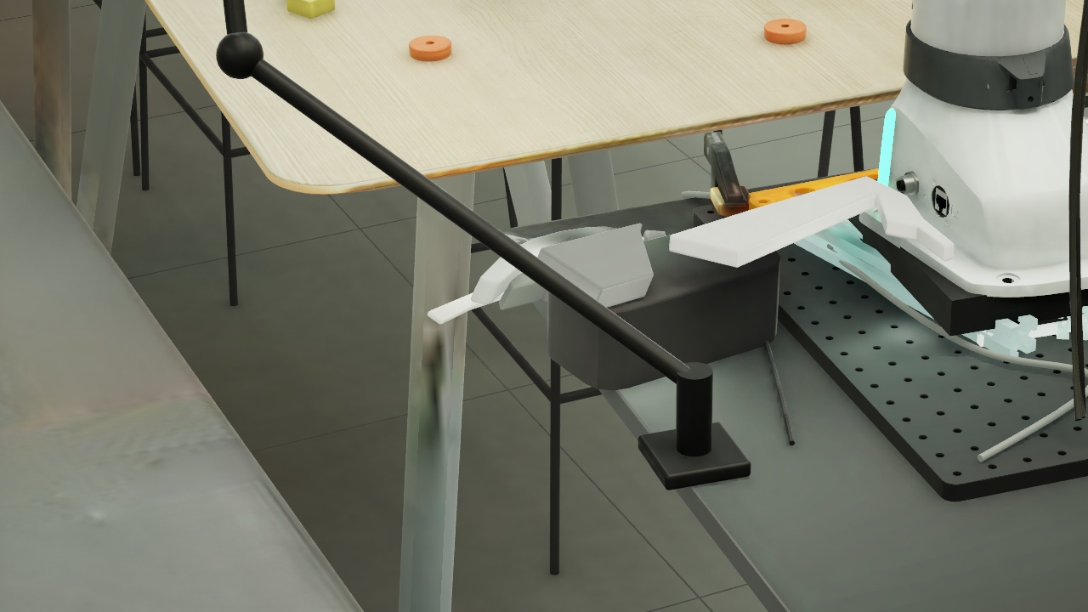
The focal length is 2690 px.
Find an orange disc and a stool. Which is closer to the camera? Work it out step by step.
Orange disc: pixel (784, 33), depth ≈ 231.6 cm
Stool: pixel (552, 394), depth ≈ 338.6 cm
Comparison: 231.6 < 338.6
Closer to the camera: orange disc
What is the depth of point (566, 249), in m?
1.915
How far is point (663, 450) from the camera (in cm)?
178.4
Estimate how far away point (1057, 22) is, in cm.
191.1
